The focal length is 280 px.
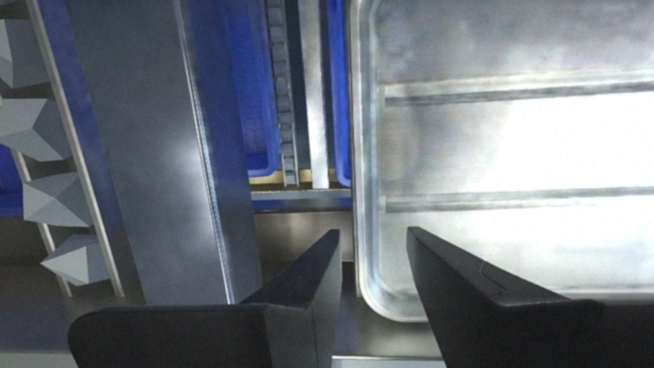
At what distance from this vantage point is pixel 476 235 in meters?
0.124

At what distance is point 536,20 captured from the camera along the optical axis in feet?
0.328

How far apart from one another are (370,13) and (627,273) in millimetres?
158

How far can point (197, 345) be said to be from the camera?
3.7cm

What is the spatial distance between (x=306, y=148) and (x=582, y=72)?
2.727ft

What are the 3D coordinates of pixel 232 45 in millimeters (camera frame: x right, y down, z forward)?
(-214, -314, 628)

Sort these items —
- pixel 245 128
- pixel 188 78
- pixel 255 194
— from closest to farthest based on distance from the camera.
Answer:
pixel 188 78, pixel 245 128, pixel 255 194

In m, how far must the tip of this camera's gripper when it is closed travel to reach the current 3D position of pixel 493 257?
0.061

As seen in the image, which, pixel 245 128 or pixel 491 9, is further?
pixel 245 128

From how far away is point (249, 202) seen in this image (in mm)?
147

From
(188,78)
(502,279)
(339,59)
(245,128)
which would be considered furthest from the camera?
(245,128)

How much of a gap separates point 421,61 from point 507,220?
0.254ft

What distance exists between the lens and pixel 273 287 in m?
0.064

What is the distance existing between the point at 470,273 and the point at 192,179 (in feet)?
0.326

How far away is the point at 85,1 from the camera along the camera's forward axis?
94 millimetres

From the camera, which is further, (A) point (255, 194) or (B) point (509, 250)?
(A) point (255, 194)

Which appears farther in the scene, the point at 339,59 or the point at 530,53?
the point at 339,59

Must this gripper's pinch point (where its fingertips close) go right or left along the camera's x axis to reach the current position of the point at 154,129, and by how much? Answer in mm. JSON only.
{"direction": "left", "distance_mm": 83}

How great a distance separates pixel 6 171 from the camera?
0.763m

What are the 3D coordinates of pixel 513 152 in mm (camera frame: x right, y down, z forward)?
(76, -13, 113)

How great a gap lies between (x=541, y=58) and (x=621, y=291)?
0.113 m

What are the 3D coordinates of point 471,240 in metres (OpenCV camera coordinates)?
(0.065, 0.026, 0.125)

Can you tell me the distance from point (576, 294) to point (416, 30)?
0.452 feet

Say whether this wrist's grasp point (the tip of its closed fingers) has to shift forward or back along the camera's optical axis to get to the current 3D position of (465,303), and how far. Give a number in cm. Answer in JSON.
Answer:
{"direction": "back", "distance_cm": 4.6}

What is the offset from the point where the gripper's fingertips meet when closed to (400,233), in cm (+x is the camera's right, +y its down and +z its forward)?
(1.5, 0.1, 1.8)

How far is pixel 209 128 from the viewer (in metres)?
0.108

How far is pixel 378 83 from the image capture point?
0.110m
